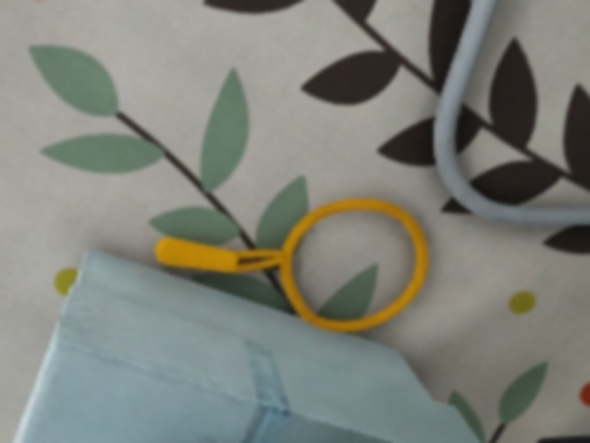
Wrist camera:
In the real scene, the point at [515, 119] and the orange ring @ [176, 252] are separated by 14.0 cm, point to point.
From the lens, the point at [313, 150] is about 22.0 cm away.
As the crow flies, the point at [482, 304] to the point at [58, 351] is 18.6 cm.
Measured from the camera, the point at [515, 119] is 23.6 cm away.
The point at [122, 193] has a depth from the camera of 20.6 cm.
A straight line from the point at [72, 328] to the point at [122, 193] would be 7.0 cm long.
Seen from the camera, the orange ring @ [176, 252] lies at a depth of 21.5 cm.
